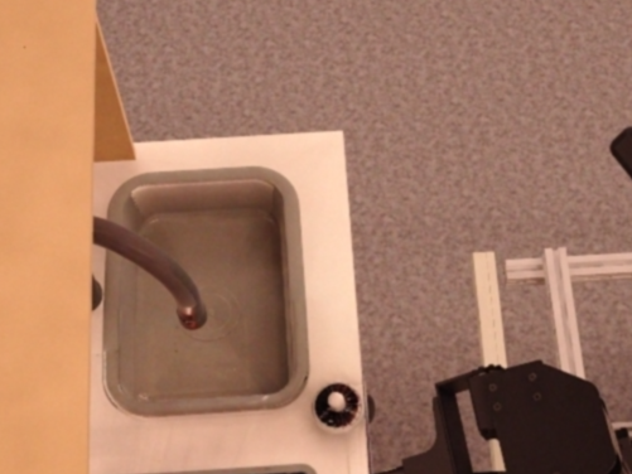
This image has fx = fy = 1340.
Query: i need the depth for the surface at column 421, row 82
Answer in metres.
Result: Around 2.1 m.
Query: i need the depth for the surface at column 234, row 30
Answer in metres.
Result: Around 2.1 m.
Query: i need the depth for the surface at column 577, row 383
Answer in metres.
Result: Around 0.8 m.
Query: i need the depth for the surface at column 357, row 136
Answer in metres.
Result: Around 2.0 m.
